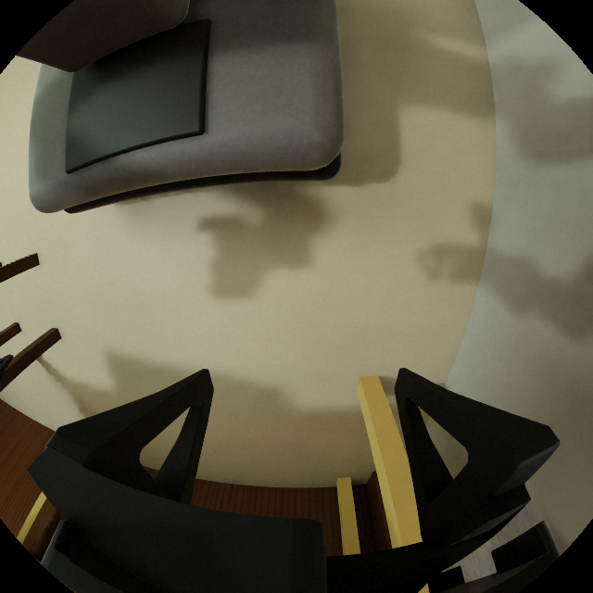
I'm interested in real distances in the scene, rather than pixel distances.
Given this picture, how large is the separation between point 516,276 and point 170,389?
20.81 inches

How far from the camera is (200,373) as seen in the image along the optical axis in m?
0.102

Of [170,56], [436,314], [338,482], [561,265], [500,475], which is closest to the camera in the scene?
[500,475]

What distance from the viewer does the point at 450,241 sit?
0.433 metres

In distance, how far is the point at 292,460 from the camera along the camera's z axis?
2.271 feet

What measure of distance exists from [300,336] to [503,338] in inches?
16.40

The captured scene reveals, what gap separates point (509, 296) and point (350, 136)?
16.29 inches

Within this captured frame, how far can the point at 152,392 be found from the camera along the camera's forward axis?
1.951 ft

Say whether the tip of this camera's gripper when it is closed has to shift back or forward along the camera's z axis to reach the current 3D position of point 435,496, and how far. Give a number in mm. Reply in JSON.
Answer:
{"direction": "back", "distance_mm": 46}

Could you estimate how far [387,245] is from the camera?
0.441 m

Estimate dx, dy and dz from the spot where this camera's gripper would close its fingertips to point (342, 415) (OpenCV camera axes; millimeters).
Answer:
(115, 269, 492)

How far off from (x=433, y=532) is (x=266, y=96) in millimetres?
311

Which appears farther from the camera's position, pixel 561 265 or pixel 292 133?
pixel 561 265

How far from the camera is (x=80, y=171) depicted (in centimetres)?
20.3

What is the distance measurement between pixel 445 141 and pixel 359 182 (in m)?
0.200

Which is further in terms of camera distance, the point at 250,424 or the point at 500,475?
the point at 250,424

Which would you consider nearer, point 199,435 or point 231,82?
point 199,435

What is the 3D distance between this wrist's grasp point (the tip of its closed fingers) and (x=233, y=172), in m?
0.231

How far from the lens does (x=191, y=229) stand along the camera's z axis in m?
0.434

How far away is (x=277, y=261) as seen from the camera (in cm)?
45.7

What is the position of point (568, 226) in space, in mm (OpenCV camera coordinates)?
(409, -105, 215)

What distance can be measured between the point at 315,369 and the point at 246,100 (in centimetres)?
50.5

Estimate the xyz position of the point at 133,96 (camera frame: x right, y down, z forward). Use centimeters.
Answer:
(-17.0, -20.9, 17.0)

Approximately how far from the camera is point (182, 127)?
0.189 m

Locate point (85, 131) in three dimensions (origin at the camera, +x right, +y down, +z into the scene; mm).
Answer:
(-244, -191, 178)

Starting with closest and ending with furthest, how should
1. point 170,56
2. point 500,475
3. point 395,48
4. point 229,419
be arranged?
point 500,475, point 170,56, point 395,48, point 229,419

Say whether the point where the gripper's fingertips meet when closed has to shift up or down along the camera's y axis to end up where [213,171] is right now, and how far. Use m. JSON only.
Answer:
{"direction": "up", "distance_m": 0.171}
